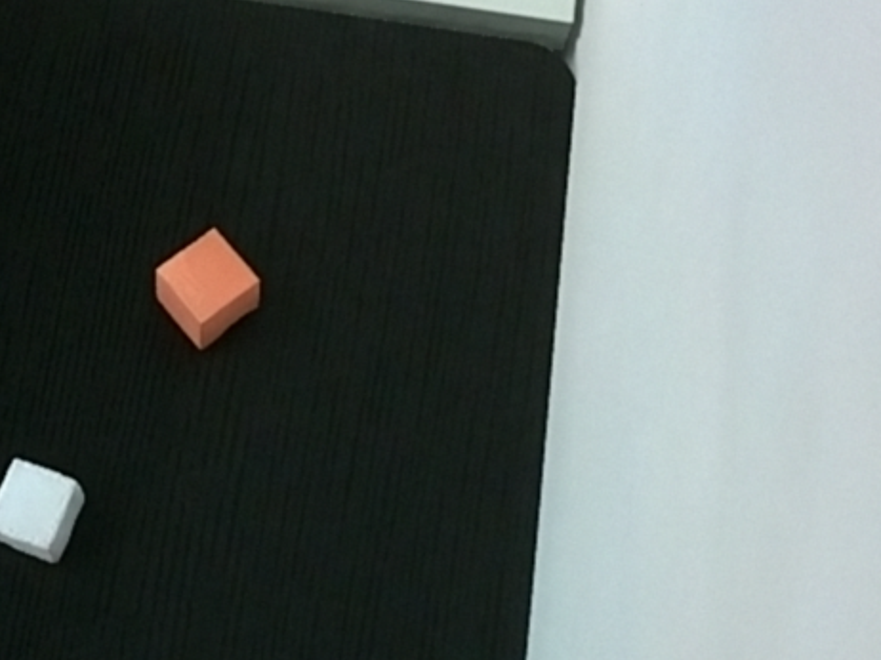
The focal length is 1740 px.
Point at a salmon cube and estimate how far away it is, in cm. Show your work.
Position in the image: (203, 308)
Edges: (179, 253), (234, 321)
Apparent size = √((234 − 179)² + (321 − 253)²) = 87 px
Actual size ≈ 4.3 cm
Depth = focal length × actual size ÷ apparent size = 1740 × 4.3 ÷ 87 = 86.0 cm
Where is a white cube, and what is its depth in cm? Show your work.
Position in the image: (33, 504)
Edges: (18, 549), (52, 471)
Apparent size = √((52 − 18)² + (549 − 471)²) = 85 px
Actual size ≈ 3.9 cm
Depth = focal length × actual size ÷ apparent size = 1740 × 3.9 ÷ 85 = 79.8 cm
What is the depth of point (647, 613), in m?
0.549
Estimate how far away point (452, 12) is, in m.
0.907
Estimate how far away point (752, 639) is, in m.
0.430
